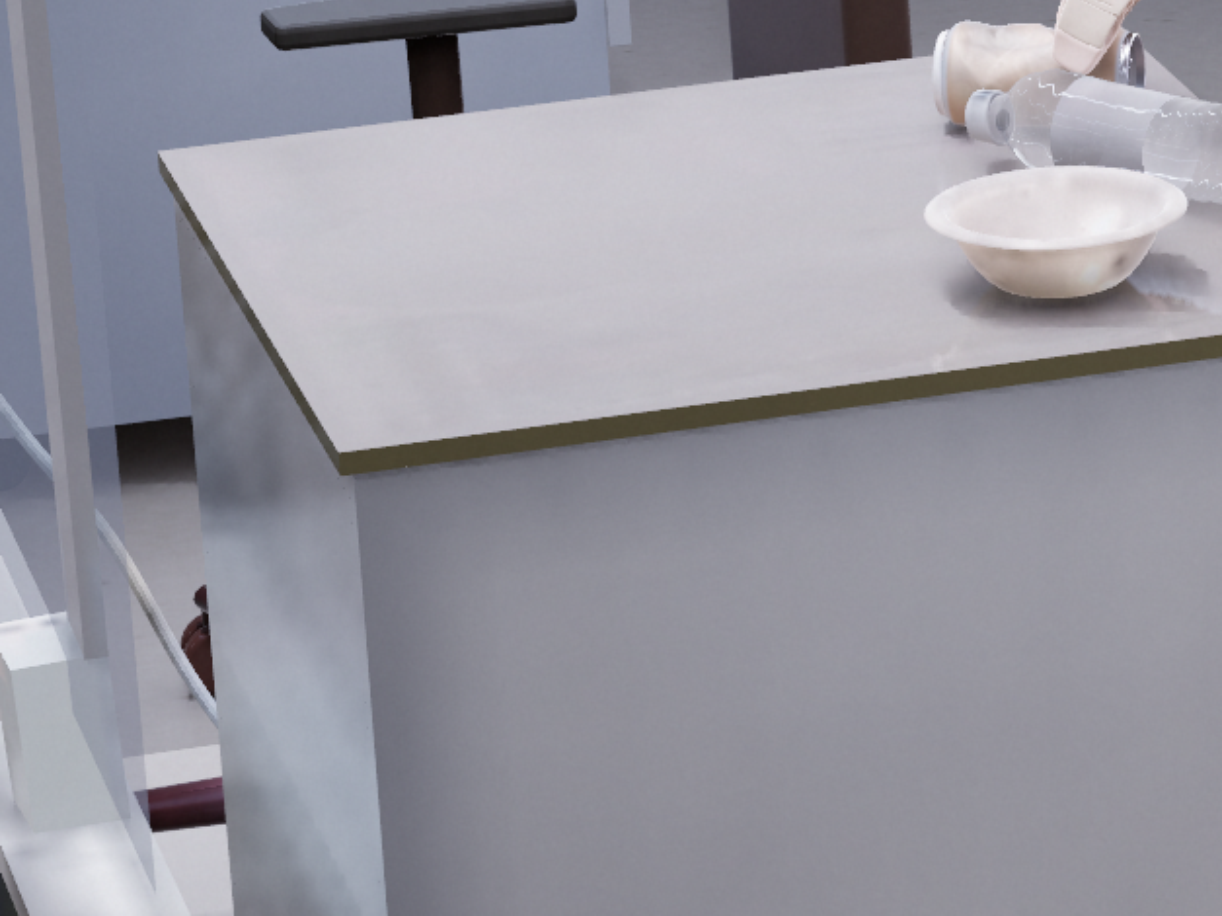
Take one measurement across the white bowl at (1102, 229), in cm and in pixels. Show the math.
Real size ~ 12.6 cm
Edge pixels: (935, 231), (1157, 231)
Apparent size = 1157 - 935 = 222 px
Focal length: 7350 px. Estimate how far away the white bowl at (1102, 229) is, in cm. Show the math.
Distance = focal length * real size / apparent size = 7350 * 12.6 / 222 = 417.2 cm
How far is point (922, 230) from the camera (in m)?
4.316
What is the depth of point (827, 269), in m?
4.254
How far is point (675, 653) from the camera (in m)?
4.079
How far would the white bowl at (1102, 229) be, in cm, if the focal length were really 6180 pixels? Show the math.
Distance = focal length * real size / apparent size = 6180 * 12.6 / 222 = 350.8 cm
